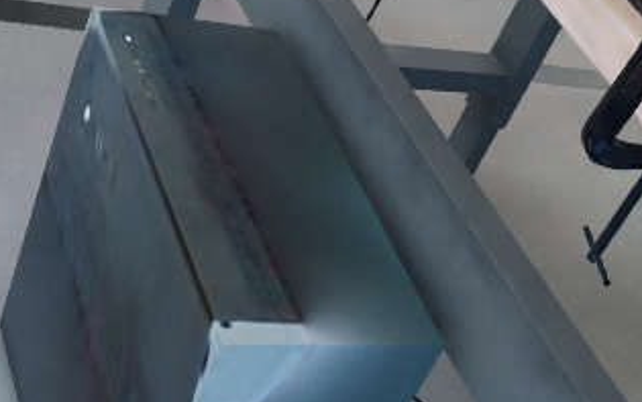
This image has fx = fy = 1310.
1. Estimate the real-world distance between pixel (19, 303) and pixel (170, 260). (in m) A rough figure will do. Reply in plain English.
As the crow flies, pixel (19, 303) to pixel (170, 260) is 0.5 metres.
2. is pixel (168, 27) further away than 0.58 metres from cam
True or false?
true
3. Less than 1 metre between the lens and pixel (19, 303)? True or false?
false
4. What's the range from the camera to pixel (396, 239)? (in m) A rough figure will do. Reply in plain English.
The camera is separated from pixel (396, 239) by 1.3 metres.
